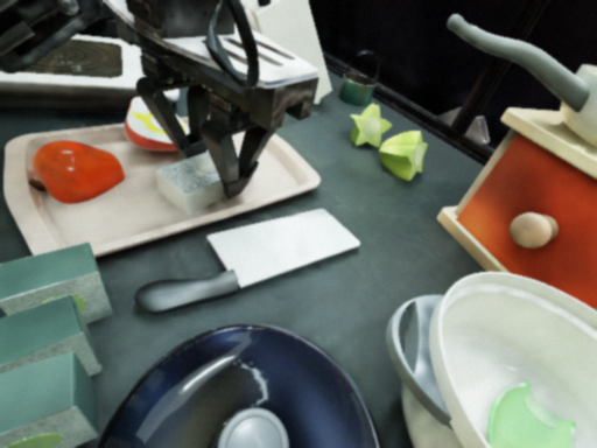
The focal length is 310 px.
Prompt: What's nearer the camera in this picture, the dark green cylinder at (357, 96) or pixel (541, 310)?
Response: pixel (541, 310)

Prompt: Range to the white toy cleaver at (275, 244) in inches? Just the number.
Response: 8.7

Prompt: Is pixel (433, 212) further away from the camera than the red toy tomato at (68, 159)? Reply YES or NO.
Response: YES.

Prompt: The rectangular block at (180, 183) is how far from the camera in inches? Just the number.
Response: 8.8

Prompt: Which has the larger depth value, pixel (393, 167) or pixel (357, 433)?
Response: pixel (393, 167)

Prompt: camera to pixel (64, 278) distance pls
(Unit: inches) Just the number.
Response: 5.4

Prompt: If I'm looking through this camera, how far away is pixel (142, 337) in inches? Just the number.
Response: 6.4

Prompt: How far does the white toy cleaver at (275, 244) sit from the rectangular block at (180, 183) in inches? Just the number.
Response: 3.2

